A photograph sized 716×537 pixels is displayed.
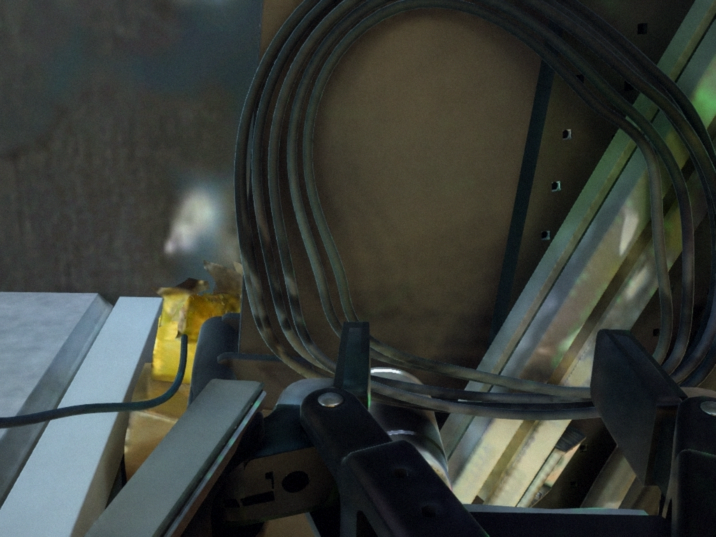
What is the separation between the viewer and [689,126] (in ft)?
0.846

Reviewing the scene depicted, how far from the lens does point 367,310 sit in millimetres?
333

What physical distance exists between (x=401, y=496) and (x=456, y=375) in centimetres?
20.2

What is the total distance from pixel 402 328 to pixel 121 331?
0.762 m

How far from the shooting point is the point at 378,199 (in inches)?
12.36

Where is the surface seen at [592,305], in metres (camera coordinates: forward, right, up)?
(0.291, 0.109, -0.017)

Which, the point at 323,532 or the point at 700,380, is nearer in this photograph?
the point at 323,532

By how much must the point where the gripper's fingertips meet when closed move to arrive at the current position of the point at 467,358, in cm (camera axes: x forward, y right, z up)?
(18.0, 2.9, -2.9)

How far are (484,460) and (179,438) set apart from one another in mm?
239

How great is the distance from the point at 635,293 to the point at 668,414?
0.177 m

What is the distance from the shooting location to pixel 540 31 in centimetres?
25.9

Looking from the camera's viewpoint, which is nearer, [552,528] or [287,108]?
[552,528]

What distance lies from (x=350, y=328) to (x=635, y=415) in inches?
2.69

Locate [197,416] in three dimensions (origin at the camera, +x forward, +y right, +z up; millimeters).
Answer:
(108, -28, -25)

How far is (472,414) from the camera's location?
0.288 m

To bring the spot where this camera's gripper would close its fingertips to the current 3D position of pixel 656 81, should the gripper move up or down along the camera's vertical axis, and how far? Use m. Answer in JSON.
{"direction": "up", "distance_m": 0.098}

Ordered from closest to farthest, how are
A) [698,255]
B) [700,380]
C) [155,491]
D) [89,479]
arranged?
[155,491] → [700,380] → [698,255] → [89,479]

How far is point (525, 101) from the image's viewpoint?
0.307 meters

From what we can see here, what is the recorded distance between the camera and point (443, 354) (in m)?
0.349

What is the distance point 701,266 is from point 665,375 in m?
0.231

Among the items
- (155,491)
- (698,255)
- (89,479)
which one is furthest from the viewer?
(89,479)

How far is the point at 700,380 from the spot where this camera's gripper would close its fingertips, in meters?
0.149

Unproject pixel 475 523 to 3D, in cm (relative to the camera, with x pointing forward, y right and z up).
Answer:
(8.5, 1.6, -3.4)

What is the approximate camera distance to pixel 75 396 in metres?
0.801

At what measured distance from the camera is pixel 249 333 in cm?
32.9

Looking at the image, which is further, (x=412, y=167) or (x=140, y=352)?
(x=140, y=352)

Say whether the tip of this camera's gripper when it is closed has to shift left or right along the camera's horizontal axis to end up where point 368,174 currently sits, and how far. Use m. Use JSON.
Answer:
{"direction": "left", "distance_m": 0.027}
